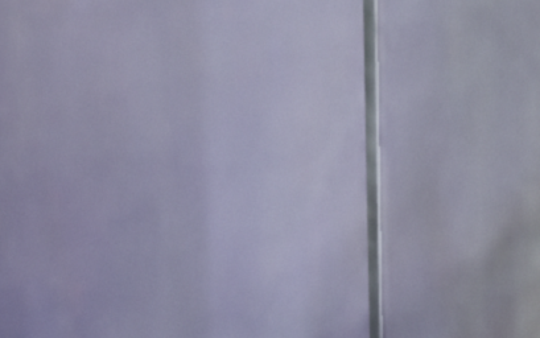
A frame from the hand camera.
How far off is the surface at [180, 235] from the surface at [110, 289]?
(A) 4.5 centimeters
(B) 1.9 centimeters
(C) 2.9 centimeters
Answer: (B)
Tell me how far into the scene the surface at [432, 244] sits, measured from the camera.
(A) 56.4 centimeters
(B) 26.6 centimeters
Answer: (B)
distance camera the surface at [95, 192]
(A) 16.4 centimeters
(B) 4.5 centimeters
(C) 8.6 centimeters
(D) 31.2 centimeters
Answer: (A)
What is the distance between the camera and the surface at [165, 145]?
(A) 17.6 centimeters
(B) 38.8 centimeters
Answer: (A)
